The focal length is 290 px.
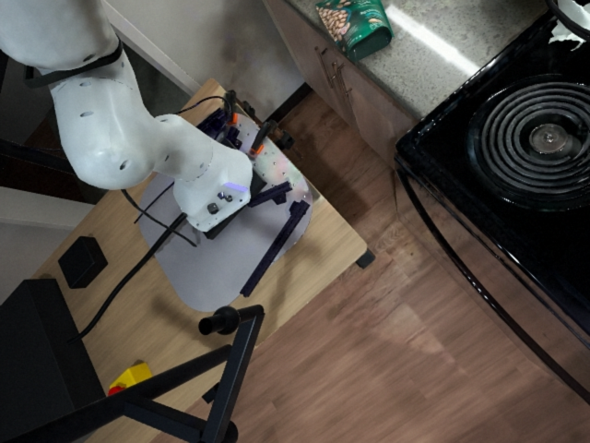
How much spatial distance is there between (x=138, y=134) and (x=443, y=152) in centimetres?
50.2

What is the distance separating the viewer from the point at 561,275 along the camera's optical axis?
45.0 centimetres

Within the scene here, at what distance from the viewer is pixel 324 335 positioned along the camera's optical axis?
1.460m

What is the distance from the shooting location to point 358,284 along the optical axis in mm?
1440

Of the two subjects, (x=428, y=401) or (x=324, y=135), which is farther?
(x=324, y=135)

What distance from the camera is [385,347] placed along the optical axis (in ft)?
4.451

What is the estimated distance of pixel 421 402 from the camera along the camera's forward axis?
50.21 inches

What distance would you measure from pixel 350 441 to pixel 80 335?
1.224m

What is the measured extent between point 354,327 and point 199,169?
3.767 ft

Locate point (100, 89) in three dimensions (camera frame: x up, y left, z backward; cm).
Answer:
(17.0, 25.2, -37.8)

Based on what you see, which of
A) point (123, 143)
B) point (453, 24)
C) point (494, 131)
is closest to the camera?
point (123, 143)

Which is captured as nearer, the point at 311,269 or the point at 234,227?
the point at 311,269

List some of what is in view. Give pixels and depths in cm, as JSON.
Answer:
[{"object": "green packet", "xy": [368, 31], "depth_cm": 61.8}]

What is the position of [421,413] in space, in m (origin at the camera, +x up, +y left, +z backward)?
(-0.836, -0.551, -1.269)

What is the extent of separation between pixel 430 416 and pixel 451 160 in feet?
4.053

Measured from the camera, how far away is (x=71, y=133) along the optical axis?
0.358 metres

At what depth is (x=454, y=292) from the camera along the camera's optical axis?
1293 millimetres

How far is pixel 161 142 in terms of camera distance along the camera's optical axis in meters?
0.443
